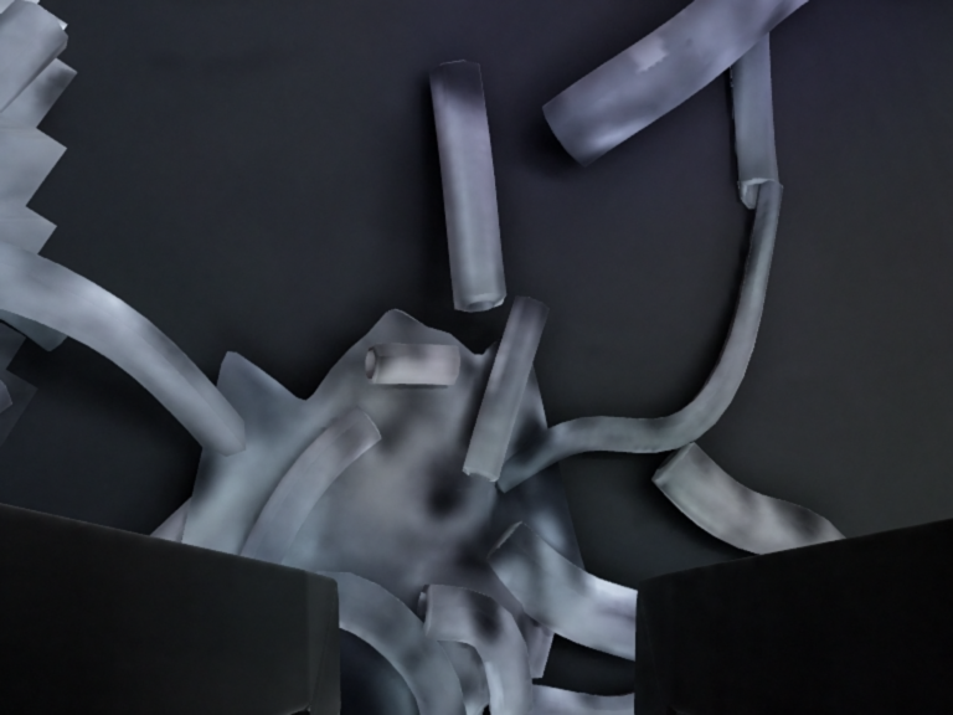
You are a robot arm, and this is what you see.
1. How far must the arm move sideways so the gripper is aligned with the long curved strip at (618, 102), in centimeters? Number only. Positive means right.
+2.2
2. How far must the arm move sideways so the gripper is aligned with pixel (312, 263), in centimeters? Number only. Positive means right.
-2.9
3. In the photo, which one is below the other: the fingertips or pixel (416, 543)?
The fingertips.
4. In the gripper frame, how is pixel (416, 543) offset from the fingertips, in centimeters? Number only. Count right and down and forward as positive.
-1.1, +1.0, +6.7
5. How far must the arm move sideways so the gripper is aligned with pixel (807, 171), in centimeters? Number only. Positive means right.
+6.0
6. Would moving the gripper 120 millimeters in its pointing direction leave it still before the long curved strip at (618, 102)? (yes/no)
No.
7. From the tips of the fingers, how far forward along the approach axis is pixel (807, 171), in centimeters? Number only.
9.9
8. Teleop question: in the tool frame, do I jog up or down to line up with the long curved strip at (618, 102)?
up
